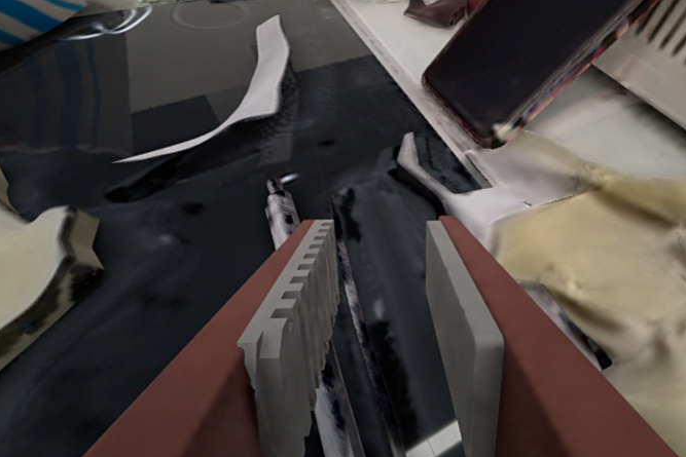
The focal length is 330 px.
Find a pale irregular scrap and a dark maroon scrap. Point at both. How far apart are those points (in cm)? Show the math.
Pale irregular scrap: at (476, 214), depth: about 14.5 cm
Dark maroon scrap: at (436, 15), depth: about 26.2 cm
Difference across the image: about 15.8 cm
Depth difference = 26.2 - 14.5 = 11.7 cm
Total distance = sqrt(difference across the image^2 + depth difference^2) = sqrt(15.8^2 + 11.7^2) = 19.7 cm
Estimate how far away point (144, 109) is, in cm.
18.2
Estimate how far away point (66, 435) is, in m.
0.097
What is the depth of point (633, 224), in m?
0.150
